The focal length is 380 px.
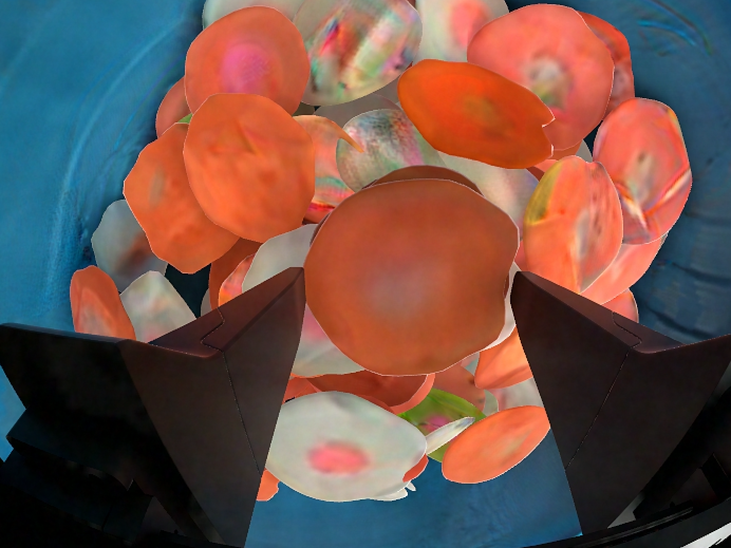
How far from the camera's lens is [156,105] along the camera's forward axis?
0.174 meters

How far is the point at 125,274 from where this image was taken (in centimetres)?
19.8

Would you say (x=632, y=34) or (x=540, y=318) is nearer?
(x=540, y=318)

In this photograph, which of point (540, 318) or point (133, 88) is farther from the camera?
point (133, 88)

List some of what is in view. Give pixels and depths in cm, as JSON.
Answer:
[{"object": "white disc", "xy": [349, 430], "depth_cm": 12.8}, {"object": "orange chip", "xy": [415, 253], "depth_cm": 10.2}]

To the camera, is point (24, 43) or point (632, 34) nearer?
point (24, 43)

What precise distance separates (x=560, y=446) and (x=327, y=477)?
3.93 inches

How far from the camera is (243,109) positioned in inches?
4.59

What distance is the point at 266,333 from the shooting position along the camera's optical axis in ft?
0.249

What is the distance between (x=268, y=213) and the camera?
138 mm

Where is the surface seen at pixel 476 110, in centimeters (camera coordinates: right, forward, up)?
(4.1, 12.8, 6.0)

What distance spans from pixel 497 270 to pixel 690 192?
0.138m

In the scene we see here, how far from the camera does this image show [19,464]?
0.036 metres

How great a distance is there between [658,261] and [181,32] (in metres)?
0.282

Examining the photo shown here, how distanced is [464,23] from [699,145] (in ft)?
0.407

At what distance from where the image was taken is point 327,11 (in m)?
0.137

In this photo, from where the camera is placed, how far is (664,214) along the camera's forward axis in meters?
0.144

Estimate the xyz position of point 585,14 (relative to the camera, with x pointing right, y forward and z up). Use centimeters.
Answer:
(9.5, 11.8, 11.2)
